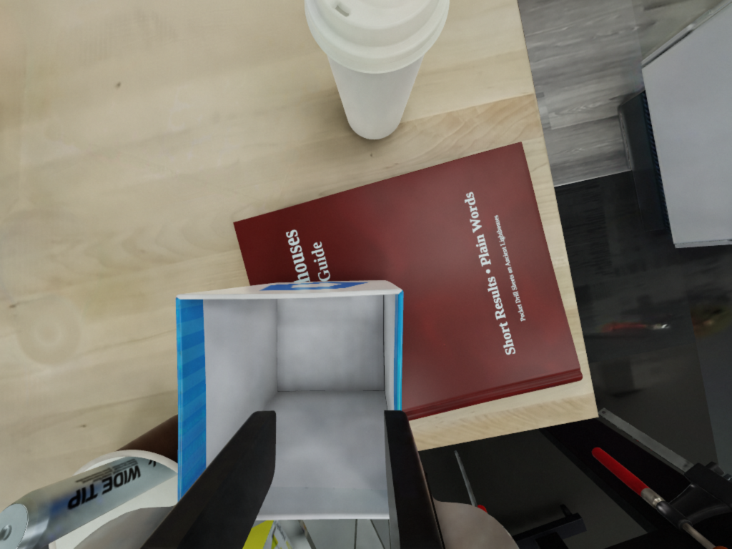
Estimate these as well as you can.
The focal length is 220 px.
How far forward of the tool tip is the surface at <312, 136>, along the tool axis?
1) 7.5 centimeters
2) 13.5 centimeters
2)

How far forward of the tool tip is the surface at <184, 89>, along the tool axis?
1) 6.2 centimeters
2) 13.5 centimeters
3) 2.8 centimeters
2)

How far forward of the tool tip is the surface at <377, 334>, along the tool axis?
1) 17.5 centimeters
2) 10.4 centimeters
2)

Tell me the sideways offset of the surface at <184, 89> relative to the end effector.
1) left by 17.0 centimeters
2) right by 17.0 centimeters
1)

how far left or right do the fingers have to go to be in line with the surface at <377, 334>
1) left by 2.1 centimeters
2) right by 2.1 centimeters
2)

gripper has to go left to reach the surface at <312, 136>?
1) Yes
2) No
1)

